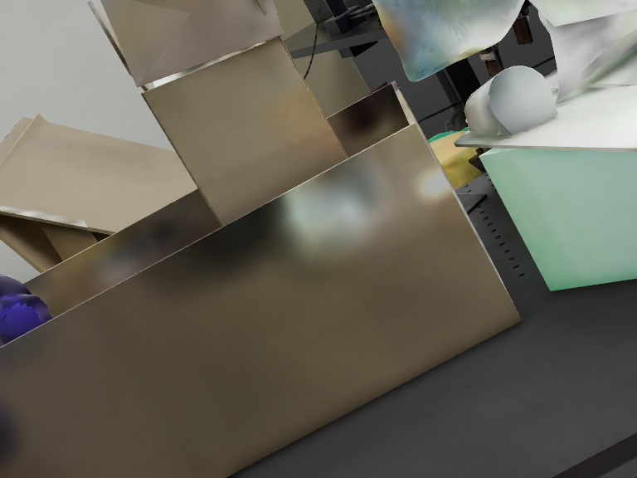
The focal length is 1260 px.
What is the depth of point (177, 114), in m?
0.93
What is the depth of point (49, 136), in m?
1.69
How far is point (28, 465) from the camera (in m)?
0.93
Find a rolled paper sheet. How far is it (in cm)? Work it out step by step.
Location: (527, 106)
Opposite edges: (495, 75), (520, 131)
Size in the image = √((520 - 495)² + (131 - 75)²) = 61 px
Actual size ≈ 4.5 cm
Distance = focal length · actual size / size in the image = 1260 · 4.5 / 61 = 93.0 cm
